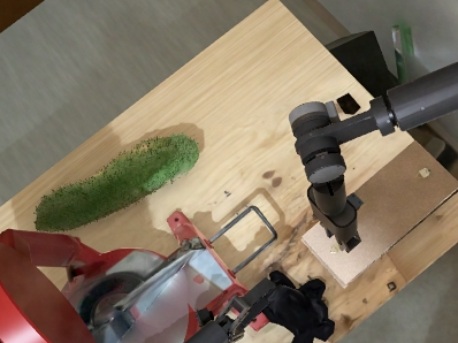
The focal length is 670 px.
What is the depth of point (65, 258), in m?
1.253
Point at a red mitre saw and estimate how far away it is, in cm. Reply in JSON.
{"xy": [140, 326], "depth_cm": 123.4}
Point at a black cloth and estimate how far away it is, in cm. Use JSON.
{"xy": [300, 313], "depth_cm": 125.5}
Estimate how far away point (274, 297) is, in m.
1.271
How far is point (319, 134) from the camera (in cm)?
89.9
